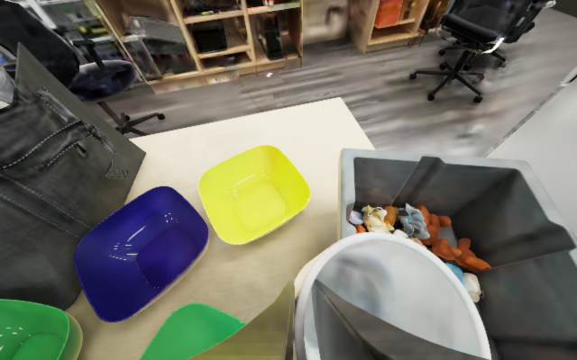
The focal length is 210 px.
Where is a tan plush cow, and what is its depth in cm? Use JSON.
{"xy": [370, 215], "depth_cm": 36.4}
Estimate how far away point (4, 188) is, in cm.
26.3
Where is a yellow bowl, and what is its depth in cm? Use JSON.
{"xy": [229, 199], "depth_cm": 48.1}
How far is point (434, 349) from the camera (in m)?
0.036
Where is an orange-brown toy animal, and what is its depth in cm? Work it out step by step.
Position in the image: (440, 250)
Edges: (458, 263), (469, 239)
Span in the image = sqrt((469 - 458)**2 + (263 - 239)**2) = 26 px
Physical span ~ 4.5 cm
Depth = focal length * physical span / span in the image = 210 * 4.5 / 26 = 36.3 cm
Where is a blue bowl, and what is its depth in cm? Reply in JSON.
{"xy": [158, 243], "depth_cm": 43.8}
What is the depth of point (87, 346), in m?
0.348
